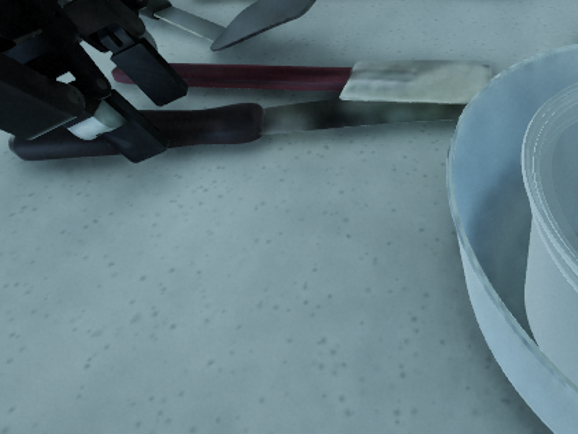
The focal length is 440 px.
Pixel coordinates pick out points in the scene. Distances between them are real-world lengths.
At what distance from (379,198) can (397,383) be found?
8.9 cm

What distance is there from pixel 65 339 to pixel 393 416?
132 mm

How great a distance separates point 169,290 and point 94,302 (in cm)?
3.1

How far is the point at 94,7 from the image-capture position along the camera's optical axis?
0.227 meters

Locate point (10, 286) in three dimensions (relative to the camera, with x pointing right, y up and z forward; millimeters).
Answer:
(-116, -27, 228)

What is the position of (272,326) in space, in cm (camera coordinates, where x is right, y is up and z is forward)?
(-0.4, -4.2, 18.9)

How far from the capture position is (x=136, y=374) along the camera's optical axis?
0.619 feet

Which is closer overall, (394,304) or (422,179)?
(394,304)

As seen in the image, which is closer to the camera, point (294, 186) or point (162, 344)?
point (162, 344)

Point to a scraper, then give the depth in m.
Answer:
(383,85), 0.255 m

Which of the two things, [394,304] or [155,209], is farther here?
[155,209]

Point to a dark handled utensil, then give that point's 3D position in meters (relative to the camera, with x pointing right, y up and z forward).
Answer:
(181, 133), at (-0.056, 0.047, 0.258)

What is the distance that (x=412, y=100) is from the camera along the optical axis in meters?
0.244

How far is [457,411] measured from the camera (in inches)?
6.04

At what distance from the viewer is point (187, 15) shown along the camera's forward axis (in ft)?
1.195

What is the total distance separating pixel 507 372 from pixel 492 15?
0.962 feet

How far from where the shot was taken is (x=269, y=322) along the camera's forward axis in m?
0.190

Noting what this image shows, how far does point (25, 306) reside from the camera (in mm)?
219

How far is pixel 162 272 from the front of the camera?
0.216 metres

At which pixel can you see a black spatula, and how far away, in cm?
(251,25), 29.2 cm
